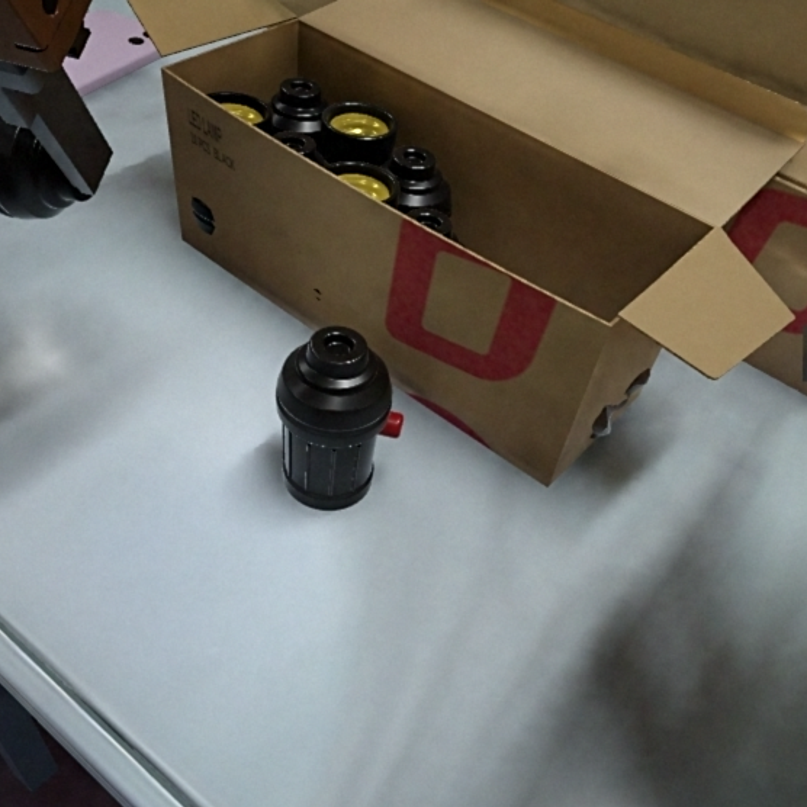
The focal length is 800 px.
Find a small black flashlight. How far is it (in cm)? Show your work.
Location: (324, 383)
Opposite edges: (281, 423), (393, 412)
Apparent span = √((393 − 281)² + (423 − 412)²) = 113 px
Real span ≈ 3.9 cm
Depth = focal length × real span ÷ apparent span = 800 × 3.9 ÷ 113 = 27.6 cm
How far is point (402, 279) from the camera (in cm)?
30.1
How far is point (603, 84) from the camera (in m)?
0.354
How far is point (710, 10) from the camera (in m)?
0.411
